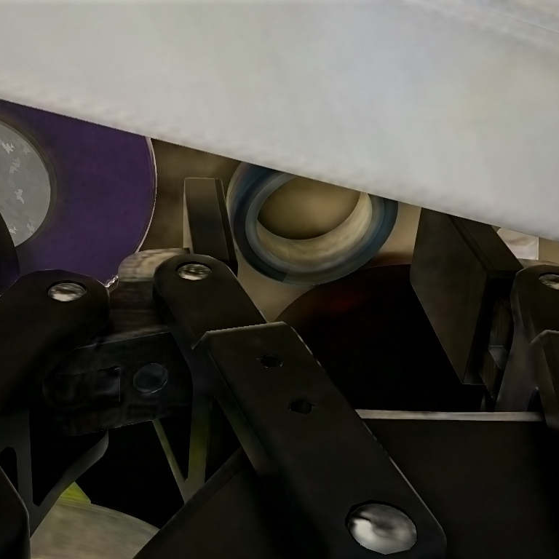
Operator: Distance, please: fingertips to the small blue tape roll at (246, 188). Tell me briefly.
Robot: 0.7 inches.
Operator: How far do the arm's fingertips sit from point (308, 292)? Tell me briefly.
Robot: About 1.6 inches from point (308, 292).
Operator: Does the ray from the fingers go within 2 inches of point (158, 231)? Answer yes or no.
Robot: yes
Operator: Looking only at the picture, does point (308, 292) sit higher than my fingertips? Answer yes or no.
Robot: No.
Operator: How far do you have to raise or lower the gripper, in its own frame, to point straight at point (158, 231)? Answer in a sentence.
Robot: Shift 0.5 inches down.
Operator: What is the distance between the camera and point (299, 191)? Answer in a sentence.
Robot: It's roughly 7.8 inches from the lens.
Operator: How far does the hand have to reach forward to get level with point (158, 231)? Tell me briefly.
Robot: 1.0 inches or so.
